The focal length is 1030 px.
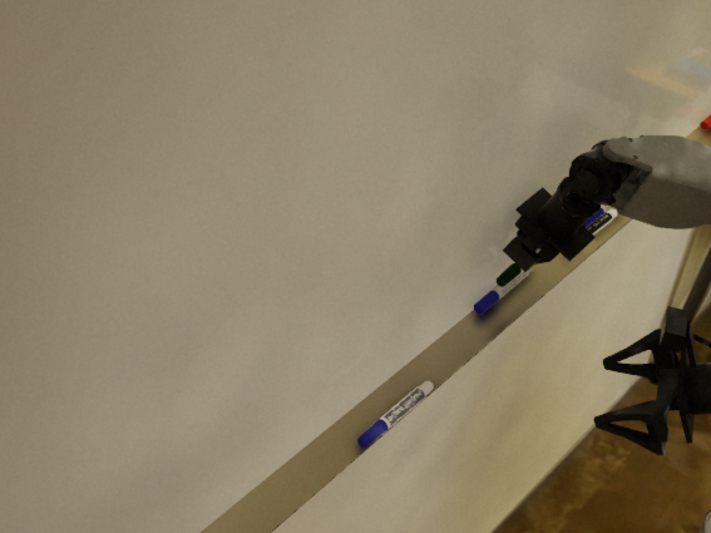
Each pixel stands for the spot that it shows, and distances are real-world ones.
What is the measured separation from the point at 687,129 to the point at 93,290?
4.346 ft

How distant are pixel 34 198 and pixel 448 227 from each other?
0.645 metres

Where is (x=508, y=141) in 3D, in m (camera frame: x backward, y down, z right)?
(-1.325, -0.163, 0.198)

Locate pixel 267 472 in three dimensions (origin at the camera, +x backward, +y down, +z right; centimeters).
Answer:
(-123.4, 24.7, -10.5)

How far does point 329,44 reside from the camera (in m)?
0.953

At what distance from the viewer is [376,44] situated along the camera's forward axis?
101.0cm

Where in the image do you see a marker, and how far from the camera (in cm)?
(390, 415), 129.9 cm

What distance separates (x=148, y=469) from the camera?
1.042 m

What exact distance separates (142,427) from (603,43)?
0.830m

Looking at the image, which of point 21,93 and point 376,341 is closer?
point 21,93

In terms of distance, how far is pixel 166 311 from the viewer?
0.948 meters

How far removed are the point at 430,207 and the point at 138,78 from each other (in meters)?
0.526

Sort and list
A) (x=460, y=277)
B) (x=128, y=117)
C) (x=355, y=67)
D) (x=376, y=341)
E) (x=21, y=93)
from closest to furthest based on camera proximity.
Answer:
1. (x=21, y=93)
2. (x=128, y=117)
3. (x=355, y=67)
4. (x=376, y=341)
5. (x=460, y=277)

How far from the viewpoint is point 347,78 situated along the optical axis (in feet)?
3.276

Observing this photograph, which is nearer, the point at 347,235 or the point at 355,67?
the point at 355,67

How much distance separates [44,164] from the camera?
762 millimetres

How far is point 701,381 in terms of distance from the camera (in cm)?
110.7

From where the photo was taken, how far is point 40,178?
2.510ft
